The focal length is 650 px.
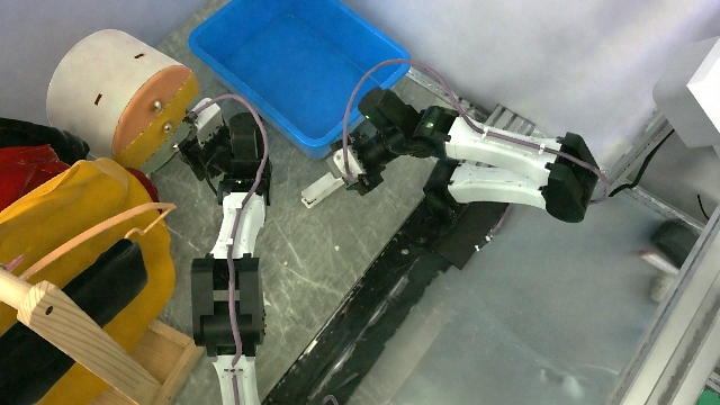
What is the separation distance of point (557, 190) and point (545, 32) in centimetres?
37.5

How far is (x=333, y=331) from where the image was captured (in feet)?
4.10

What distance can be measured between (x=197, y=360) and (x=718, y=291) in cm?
103.4

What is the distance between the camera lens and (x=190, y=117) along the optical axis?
3.551ft

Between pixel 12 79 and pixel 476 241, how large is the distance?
945 millimetres

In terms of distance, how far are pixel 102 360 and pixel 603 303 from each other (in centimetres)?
93.4

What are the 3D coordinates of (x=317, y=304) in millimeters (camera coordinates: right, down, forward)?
(-82, 199, 1274)

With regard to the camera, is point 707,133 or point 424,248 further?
point 424,248

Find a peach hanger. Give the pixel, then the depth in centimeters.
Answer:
(34, 270), 76.7 centimeters

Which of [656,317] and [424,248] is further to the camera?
[424,248]

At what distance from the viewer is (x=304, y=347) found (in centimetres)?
123.9

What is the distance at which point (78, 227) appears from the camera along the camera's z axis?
0.96 metres

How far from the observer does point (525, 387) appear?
4.024 feet

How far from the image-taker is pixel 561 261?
4.366 feet

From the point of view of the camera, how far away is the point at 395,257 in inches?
51.78

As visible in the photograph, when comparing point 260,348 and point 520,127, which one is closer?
point 260,348

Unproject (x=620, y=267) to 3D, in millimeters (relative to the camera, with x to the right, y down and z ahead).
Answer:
(532, 132, 1334)

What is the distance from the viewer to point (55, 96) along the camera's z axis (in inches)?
46.93

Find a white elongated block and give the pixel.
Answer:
(332, 185)
